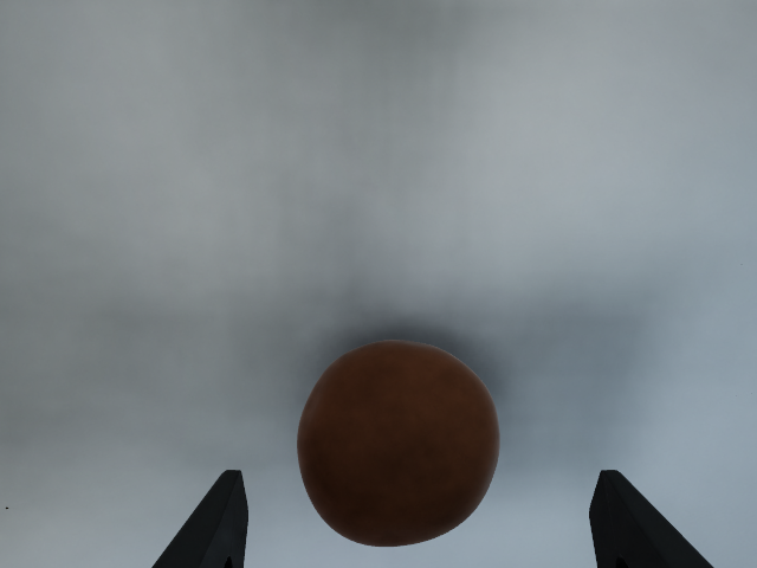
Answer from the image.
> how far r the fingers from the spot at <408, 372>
2.4cm
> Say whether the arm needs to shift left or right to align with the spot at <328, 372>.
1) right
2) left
2)
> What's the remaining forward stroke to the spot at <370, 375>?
0.9cm
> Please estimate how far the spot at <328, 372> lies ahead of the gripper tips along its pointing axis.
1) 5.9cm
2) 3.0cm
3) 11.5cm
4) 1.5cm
4)
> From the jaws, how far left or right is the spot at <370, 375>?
Left: 0.9cm
